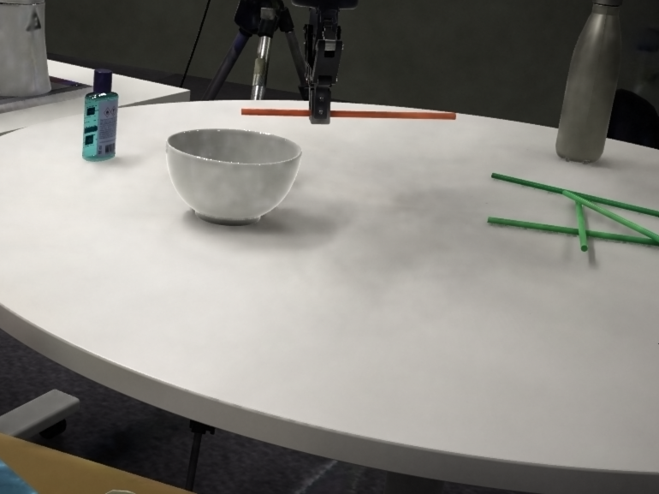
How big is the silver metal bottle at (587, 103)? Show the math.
Real span ≈ 22.6 cm
Opposite edges: (576, 161), (607, 5)
Span in pixels = √((607 - 576)² + (161 - 5)²) = 159 px
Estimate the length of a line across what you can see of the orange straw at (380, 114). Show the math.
Real span ≈ 14.2 cm
Opposite edges: (330, 113), (456, 116)
Span in pixels = √((456 - 330)² + (116 - 113)²) = 126 px
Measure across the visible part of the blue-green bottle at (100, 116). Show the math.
Real span ≈ 8.8 cm
Opposite edges: (98, 161), (102, 93)
Span in pixels = √((102 - 98)² + (161 - 93)²) = 68 px
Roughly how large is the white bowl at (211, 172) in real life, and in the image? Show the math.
Real span ≈ 13.5 cm
Opposite edges: (170, 177), (295, 177)
Span in pixels = 295 - 170 = 125 px
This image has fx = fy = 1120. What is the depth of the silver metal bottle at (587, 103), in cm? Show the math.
Distance from the camera = focal length × real span / span in pixels = 1120 × 22.6 / 159 = 159.2 cm
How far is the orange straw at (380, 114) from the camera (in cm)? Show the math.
Distance from the camera = focal length × real span / span in pixels = 1120 × 14.2 / 126 = 126.2 cm
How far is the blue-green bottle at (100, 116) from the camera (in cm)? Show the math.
Distance from the camera = focal length × real span / span in pixels = 1120 × 8.8 / 68 = 144.9 cm
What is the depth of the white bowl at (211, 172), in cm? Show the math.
Distance from the camera = focal length × real span / span in pixels = 1120 × 13.5 / 125 = 121.0 cm
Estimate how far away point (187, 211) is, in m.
1.27
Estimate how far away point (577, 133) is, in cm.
162.4
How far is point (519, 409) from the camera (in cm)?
86.2
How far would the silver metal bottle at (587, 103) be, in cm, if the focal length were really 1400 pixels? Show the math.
Distance from the camera = focal length × real span / span in pixels = 1400 × 22.6 / 159 = 199.0 cm
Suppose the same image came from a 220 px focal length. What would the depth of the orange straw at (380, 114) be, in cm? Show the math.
Distance from the camera = focal length × real span / span in pixels = 220 × 14.2 / 126 = 24.8 cm
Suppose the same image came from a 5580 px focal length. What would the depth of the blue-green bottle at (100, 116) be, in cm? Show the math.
Distance from the camera = focal length × real span / span in pixels = 5580 × 8.8 / 68 = 722.1 cm
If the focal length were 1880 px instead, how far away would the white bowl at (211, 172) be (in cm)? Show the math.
Distance from the camera = focal length × real span / span in pixels = 1880 × 13.5 / 125 = 203.0 cm
